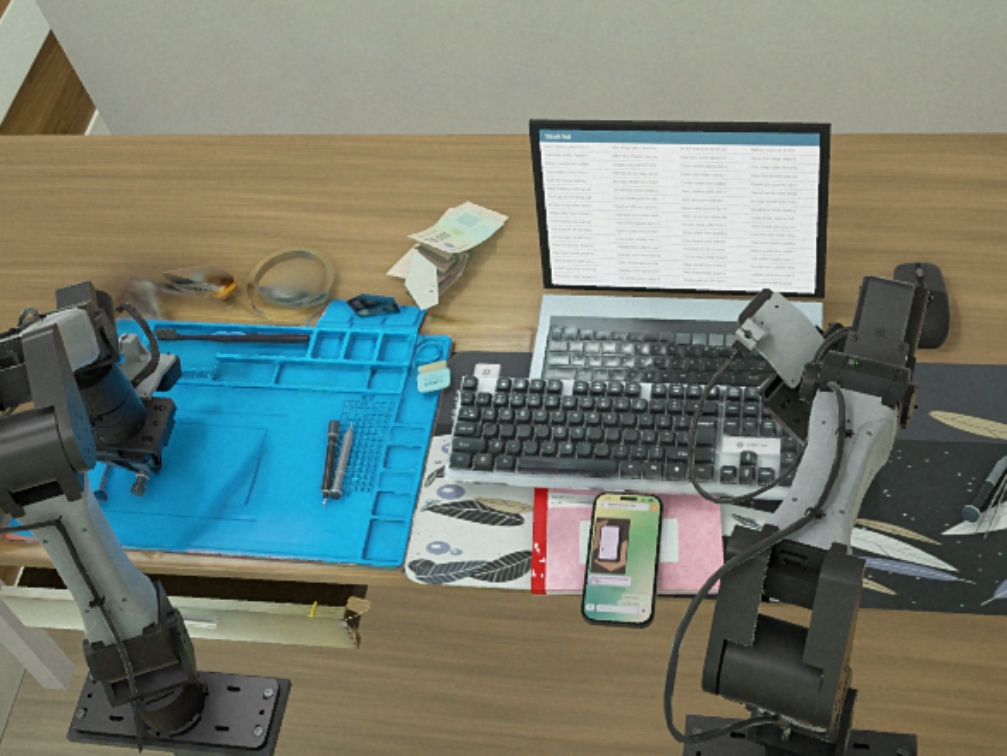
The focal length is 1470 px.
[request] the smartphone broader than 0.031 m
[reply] yes
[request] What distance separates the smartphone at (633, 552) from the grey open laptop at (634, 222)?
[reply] About 0.37 m apart.
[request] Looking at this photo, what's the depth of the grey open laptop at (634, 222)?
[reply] Roughly 1.63 m from the viewpoint.
